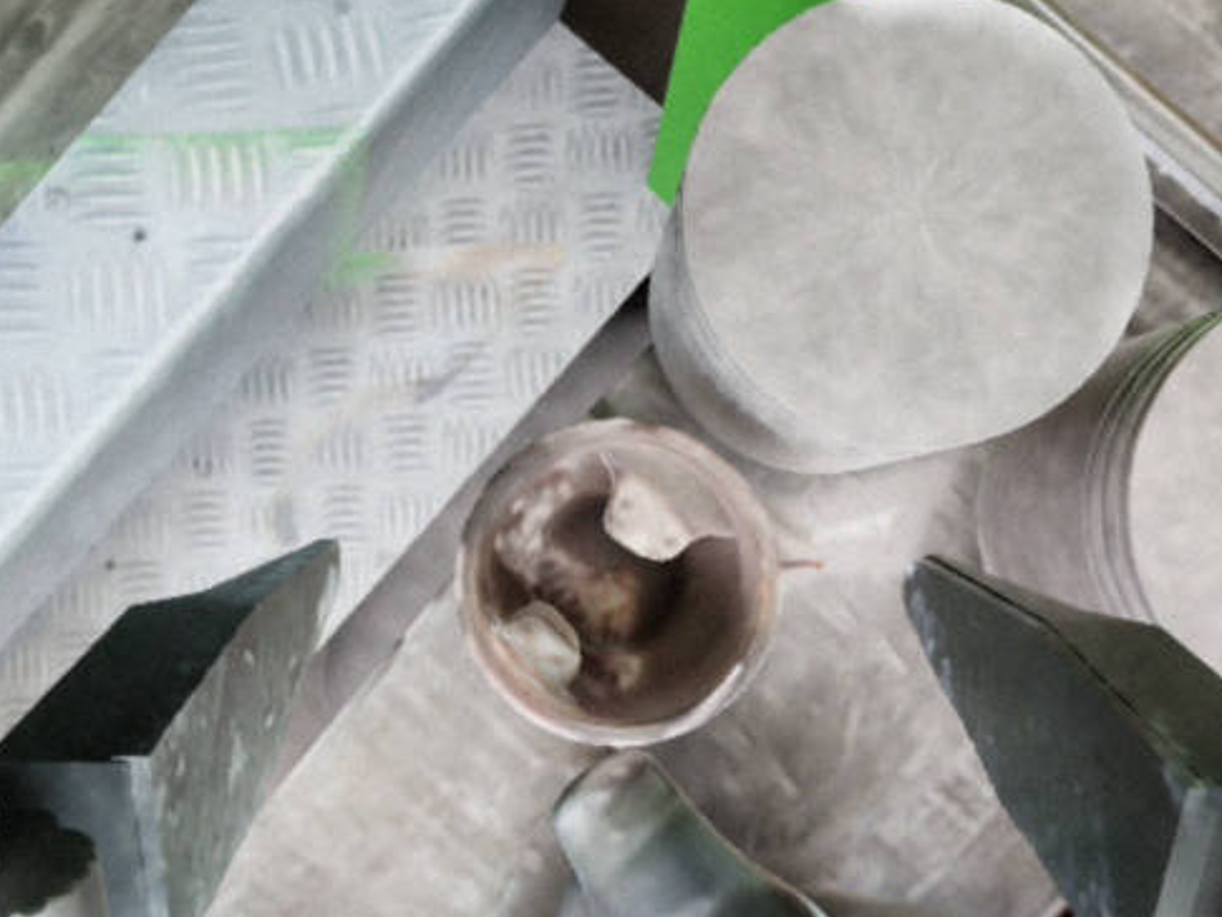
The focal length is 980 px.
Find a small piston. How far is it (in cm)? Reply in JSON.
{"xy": [588, 558], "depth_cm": 21.4}
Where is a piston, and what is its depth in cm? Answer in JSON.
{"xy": [822, 313], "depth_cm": 15.9}
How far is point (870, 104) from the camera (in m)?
0.16
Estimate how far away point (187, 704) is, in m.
0.08
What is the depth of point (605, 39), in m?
0.76
